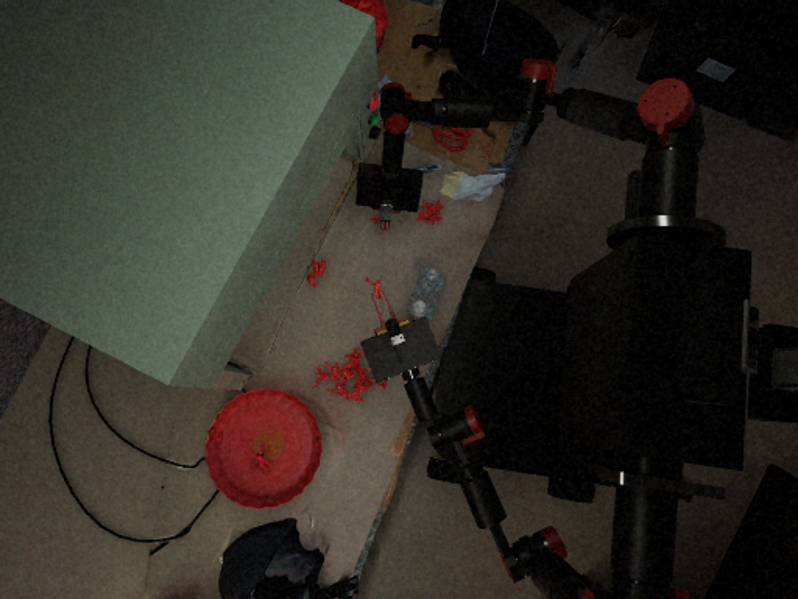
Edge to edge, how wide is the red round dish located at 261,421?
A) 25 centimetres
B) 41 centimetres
A) 25 centimetres
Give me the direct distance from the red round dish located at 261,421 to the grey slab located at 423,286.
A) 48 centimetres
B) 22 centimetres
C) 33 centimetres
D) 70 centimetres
A) 48 centimetres
